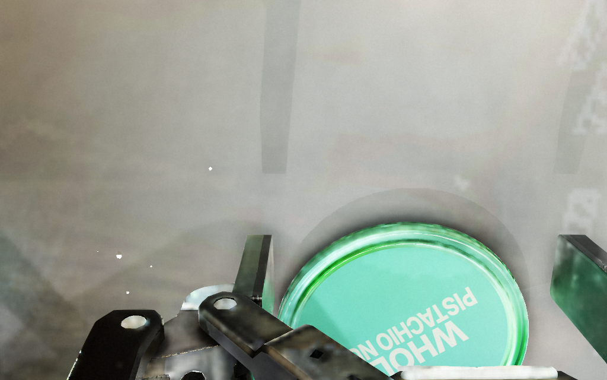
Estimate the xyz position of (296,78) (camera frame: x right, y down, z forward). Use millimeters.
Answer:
(-2, -33, 156)

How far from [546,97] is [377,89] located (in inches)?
2.01

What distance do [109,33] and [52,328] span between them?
0.347 feet

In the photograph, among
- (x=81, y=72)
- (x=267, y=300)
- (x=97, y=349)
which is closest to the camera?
(x=97, y=349)

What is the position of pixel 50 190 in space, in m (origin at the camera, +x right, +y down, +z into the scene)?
(-0.082, 0.000, 0.168)

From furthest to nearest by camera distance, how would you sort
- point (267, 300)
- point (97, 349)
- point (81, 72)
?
point (81, 72)
point (267, 300)
point (97, 349)

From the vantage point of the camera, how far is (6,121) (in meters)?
0.16

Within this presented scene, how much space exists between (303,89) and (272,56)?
0.043 ft

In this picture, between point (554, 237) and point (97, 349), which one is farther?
point (554, 237)

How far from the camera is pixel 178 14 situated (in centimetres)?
15.0

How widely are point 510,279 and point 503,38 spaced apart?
7.6cm

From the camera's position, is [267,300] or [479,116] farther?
[479,116]

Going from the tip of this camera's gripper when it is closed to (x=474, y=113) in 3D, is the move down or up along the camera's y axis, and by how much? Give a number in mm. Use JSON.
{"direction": "up", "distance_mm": 42}

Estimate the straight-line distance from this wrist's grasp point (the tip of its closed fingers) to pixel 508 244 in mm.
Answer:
35

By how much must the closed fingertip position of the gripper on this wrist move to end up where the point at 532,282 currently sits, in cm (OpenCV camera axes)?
(4.5, 1.3, 0.7)

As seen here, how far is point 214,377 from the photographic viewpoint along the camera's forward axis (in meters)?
0.11

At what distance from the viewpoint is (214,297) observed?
4.51 inches

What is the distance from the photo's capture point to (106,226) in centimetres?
17.2

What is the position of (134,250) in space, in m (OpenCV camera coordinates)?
(-0.057, 0.020, 0.175)

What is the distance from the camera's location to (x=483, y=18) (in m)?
0.15

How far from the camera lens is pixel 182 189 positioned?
0.550 ft

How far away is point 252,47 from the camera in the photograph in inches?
6.02

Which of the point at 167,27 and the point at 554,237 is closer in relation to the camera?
the point at 167,27

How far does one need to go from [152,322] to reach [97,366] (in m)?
0.01

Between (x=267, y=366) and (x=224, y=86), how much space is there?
0.09 meters

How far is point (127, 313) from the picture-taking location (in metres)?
0.11

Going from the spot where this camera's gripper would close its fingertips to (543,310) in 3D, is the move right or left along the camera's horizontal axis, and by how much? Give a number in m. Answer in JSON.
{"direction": "right", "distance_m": 0.050}
